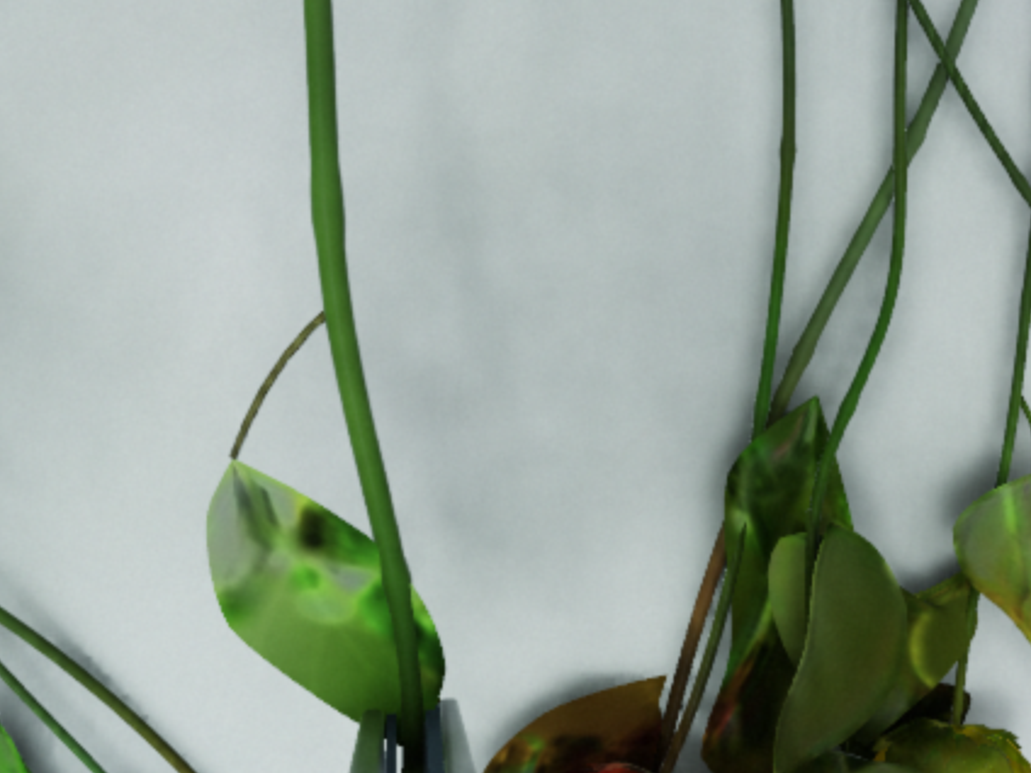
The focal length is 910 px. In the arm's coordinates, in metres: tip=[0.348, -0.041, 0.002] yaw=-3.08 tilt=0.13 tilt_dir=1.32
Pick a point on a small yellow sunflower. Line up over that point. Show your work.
Small yellow sunflower: pixel (1010, 553)
Where the gripper would land: (421, 559)
Offset right in the image ≈ 0.193 m
Offset up in the image ≈ 0.005 m
Image right, in the arm's axes = (cos(yaw), sin(yaw)) = (cos(-3.08), sin(-3.08)) = (-0.998, -0.062)
Image up, in the arm's axes = (-sin(yaw), cos(yaw)) = (0.062, -0.998)
Move = offset right · image right + offset up · image up = 0.193 · (-0.998, -0.062) + 0.005 · (0.062, -0.998) = (-0.192, -0.017) m
Goal = tip + move = (0.348, -0.041) + (-0.192, -0.017) = (0.156, -0.058) m
Length of the move = √((-0.192)² + (-0.017)²) = 0.193 m
Lined up already (within 0.02 m)? 0.193 ≥ 0.02, so no
